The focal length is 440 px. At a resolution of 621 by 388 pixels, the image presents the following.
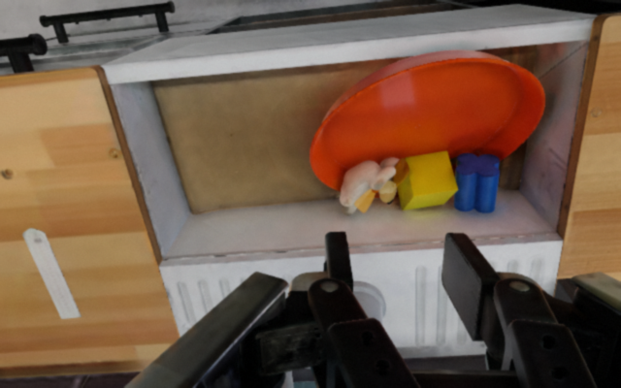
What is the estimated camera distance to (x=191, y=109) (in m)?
0.39

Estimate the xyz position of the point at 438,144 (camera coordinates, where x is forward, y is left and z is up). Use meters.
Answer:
(0.391, -0.114, 0.045)

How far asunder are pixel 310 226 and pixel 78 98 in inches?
8.31

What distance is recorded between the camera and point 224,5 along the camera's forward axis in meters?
0.81

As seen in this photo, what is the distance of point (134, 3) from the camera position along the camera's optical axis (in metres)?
0.81

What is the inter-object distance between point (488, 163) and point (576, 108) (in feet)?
0.29

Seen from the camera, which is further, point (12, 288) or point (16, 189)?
point (12, 288)

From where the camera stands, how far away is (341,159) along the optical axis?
39.4 centimetres

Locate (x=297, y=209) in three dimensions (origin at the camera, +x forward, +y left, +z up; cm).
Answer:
(43.3, 1.3, -1.5)

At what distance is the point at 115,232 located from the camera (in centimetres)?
35.2

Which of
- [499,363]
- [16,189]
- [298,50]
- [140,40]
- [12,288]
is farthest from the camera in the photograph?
[140,40]

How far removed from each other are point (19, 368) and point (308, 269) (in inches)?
12.04

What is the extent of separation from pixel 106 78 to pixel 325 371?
271 millimetres

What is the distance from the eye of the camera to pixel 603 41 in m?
0.28

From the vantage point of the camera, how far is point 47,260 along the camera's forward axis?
0.37 meters

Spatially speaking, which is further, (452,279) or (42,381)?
(42,381)

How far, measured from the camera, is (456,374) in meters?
0.09

